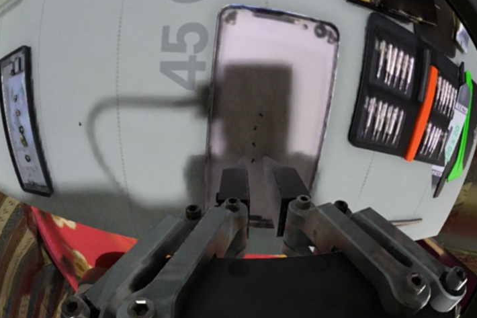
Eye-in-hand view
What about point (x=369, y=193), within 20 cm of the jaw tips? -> yes
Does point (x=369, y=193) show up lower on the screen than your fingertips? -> Yes.
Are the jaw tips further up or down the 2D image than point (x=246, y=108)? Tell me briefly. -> In the 2D image, the jaw tips appear further down.
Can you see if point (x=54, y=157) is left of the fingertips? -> yes
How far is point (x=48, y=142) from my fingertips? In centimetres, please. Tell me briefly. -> Around 19.2 cm, I'd say.
